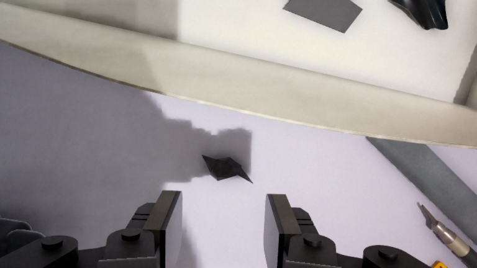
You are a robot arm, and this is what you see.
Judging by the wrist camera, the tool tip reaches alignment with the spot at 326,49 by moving up.
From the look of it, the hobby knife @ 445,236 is 249 mm from the camera.
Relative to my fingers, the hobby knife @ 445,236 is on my right.
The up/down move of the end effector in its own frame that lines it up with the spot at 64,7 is 80 mm up.
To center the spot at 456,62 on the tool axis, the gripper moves 123 mm right and 52 mm up.
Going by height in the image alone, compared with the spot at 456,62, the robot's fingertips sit lower.
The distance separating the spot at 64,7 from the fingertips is 145 mm.
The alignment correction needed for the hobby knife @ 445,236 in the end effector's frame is 124 mm right and 44 mm down.
